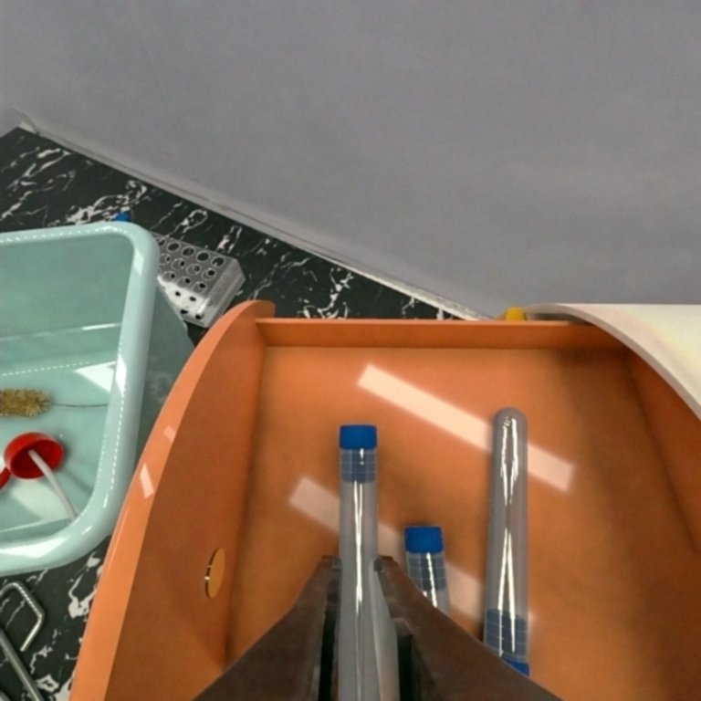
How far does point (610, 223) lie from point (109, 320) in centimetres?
42.8

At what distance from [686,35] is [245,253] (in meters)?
0.390

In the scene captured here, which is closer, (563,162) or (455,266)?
(563,162)

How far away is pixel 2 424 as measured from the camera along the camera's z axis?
1.087 feet

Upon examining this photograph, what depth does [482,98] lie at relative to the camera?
9.36 inches

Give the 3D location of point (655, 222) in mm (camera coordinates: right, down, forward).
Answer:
(216, -91, 250)

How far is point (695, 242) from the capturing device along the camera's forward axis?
24.9 centimetres

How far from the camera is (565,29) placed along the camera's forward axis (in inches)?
7.58

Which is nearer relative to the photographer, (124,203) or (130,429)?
(130,429)

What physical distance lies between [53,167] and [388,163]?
0.502 m

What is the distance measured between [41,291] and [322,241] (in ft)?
0.923

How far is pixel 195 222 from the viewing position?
1.484 ft

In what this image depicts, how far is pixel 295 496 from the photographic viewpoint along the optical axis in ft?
0.429

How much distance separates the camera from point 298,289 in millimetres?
404

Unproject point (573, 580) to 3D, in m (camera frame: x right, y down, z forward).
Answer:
(0.075, 0.077, 0.119)

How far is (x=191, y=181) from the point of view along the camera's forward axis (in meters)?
0.467

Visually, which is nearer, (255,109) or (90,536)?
(90,536)
